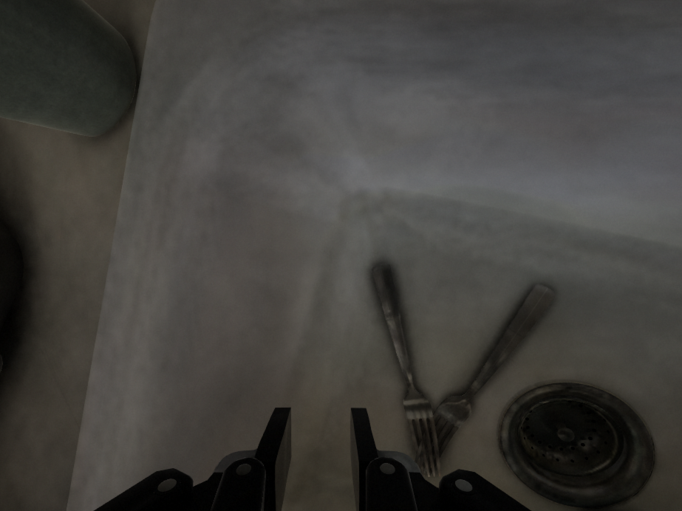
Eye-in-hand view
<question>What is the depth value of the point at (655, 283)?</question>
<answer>About 24.3 centimetres</answer>
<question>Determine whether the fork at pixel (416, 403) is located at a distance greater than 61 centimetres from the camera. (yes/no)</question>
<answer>No</answer>
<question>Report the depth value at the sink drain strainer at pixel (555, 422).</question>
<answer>About 28.9 centimetres</answer>
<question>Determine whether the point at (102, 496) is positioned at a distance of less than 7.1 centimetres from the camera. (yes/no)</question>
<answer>No</answer>
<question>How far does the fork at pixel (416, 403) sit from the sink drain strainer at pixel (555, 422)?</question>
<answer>About 13.0 centimetres</answer>
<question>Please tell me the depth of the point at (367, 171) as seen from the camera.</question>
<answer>About 22.5 centimetres</answer>
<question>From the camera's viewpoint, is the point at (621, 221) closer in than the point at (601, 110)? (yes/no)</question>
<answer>No</answer>
